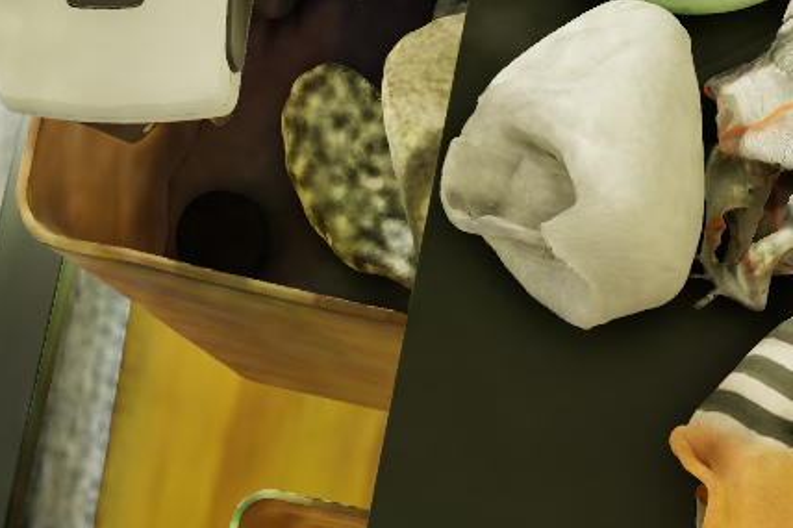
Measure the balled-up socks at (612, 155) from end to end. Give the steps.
Actual span ~ 8.0 cm
Opposite edges: (509, 270), (694, 66)
Span in pixels = sqrt((694 - 509)**2 + (270 - 66)**2) = 275 px
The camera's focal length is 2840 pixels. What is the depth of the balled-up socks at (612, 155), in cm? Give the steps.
Distance from the camera = focal length * actual span / span in pixels = 2840 * 8.0 / 275 = 82.6 cm
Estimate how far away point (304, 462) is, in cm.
230.5
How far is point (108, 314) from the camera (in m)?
2.367
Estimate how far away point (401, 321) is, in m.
0.879
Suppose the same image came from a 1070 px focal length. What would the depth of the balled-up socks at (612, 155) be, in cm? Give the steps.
Distance from the camera = focal length * actual span / span in pixels = 1070 * 8.0 / 275 = 31.1 cm
